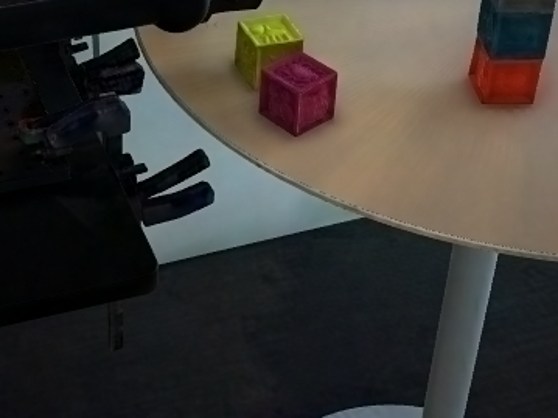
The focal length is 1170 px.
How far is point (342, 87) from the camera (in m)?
1.208
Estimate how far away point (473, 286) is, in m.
1.589
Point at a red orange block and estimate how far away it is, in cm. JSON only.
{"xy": [504, 75], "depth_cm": 116.6}
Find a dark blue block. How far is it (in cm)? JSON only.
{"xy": [499, 34], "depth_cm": 113.6}
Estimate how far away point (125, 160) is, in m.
1.164
